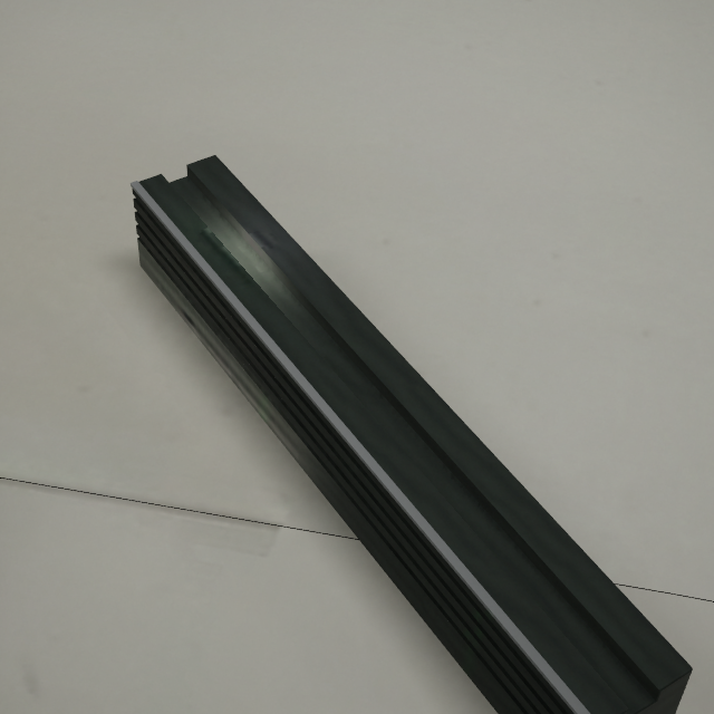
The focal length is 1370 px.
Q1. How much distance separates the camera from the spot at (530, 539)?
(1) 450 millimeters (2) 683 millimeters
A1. (1)

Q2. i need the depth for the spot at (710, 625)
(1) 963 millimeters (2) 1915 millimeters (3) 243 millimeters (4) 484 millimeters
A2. (4)

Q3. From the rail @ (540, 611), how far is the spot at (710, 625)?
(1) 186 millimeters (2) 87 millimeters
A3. (2)

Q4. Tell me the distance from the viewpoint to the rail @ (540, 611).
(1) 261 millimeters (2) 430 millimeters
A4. (2)

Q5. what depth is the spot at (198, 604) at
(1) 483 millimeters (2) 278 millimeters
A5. (1)

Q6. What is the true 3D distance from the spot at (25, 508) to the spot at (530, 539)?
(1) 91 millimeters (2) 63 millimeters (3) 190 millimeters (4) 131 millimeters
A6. (3)

